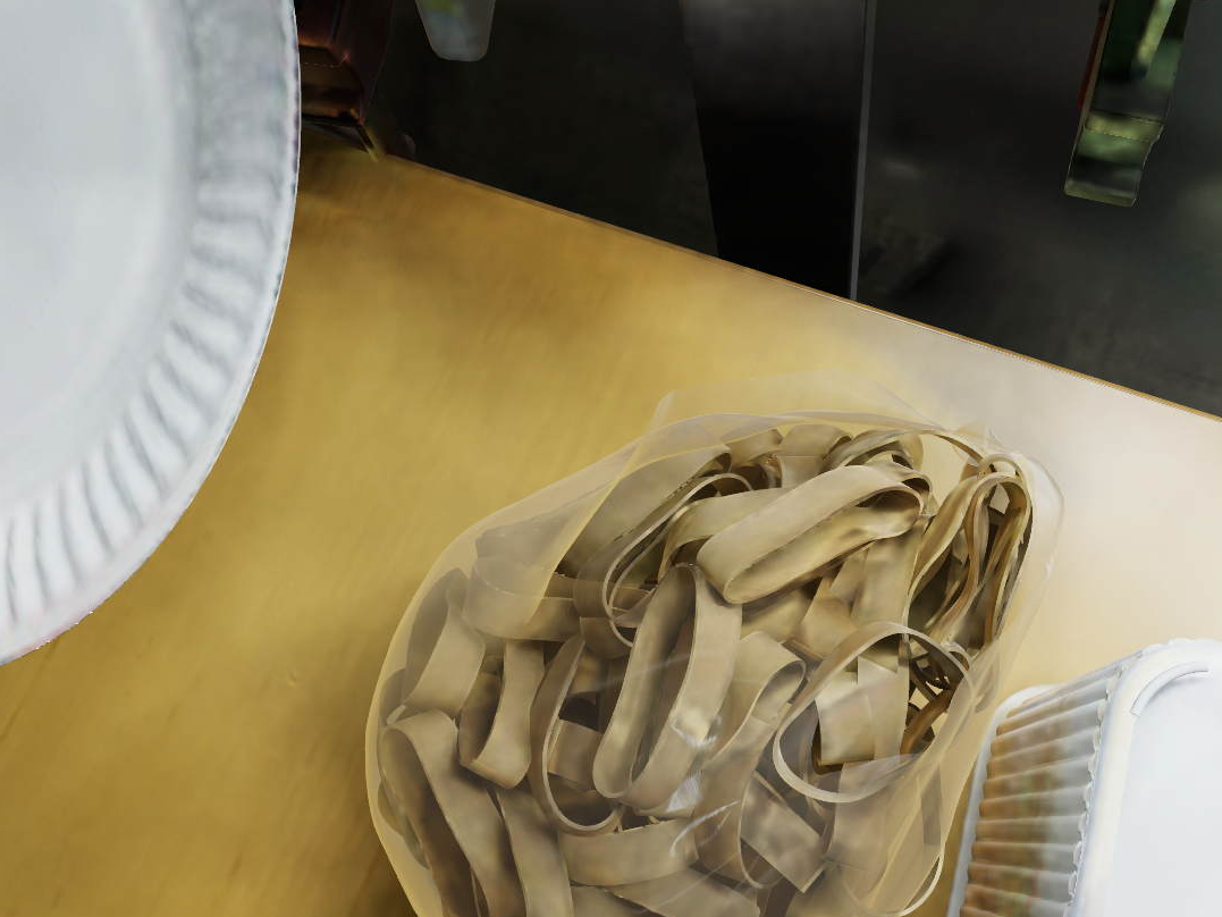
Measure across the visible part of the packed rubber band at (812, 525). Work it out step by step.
True span ≈ 5.4 cm
Endpoints: (704, 574), (904, 484)
Span in the image = sqrt((904 - 704)^2 + (574 - 484)^2) = 219 px
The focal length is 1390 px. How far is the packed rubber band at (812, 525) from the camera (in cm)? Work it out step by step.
Distance from the camera = focal length * true span / span in the image = 1390 * 5.4 / 219 = 34.3 cm
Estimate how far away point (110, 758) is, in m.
0.467
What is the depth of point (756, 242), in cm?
77.3
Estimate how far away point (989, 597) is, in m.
0.342
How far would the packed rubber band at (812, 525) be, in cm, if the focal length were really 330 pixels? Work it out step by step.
Distance from the camera = focal length * true span / span in the image = 330 * 5.4 / 219 = 8.1 cm
